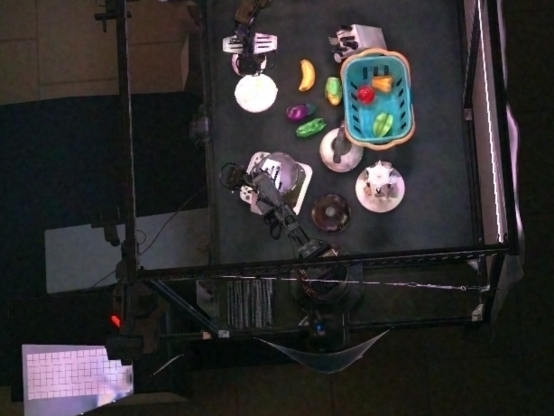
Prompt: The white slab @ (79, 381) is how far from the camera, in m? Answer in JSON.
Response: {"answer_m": 4.56}

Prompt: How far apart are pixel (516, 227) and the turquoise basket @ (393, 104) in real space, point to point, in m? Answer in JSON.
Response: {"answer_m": 1.43}

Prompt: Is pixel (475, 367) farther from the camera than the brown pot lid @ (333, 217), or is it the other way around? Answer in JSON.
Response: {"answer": "pixel (475, 367)"}

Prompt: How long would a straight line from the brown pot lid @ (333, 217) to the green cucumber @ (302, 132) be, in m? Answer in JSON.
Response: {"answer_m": 0.26}

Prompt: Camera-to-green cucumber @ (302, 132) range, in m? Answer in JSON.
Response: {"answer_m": 4.36}

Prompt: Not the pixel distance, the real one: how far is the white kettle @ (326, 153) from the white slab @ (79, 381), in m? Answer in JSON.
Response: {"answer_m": 1.01}

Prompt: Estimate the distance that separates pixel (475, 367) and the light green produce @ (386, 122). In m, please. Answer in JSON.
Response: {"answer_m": 1.05}

